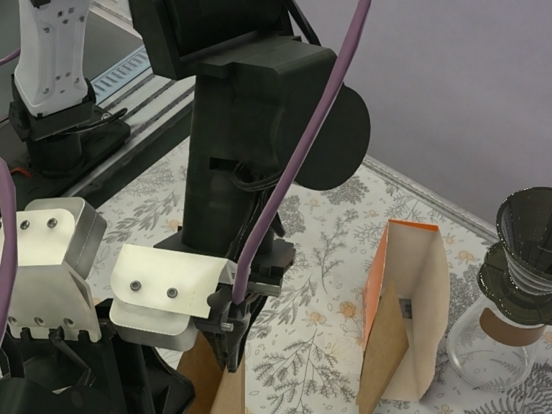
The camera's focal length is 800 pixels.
Distance of the brown coffee filter located at (391,331) from the lens? 80.1 cm
quick q: pixel (453,64) farther from cam than the dark dripper located at (530,282)? Yes
I'd like the distance from the camera to pixel (379,120). 105.6 cm
Find the distance between pixel (88,320) and the dark dripper located at (530,282). 43.8 cm
Out of pixel (100,136) and pixel (88,320), which one is the farther away? Pixel (100,136)
